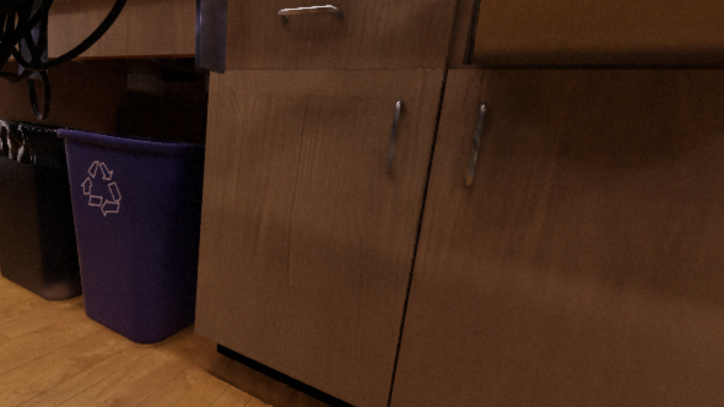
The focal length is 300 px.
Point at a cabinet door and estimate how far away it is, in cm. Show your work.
Position in the image: (300, 167)
Opposite edges: (276, 370), (328, 68)
Apparent size = sqrt((328 - 276)**2 + (370 - 68)**2) = 306 px
Real size ~ 55.9 cm
Depth = focal length * real size / apparent size = 300 * 55.9 / 306 = 54.8 cm
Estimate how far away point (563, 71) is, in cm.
36.7
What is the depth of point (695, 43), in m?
0.323
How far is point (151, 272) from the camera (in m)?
0.705
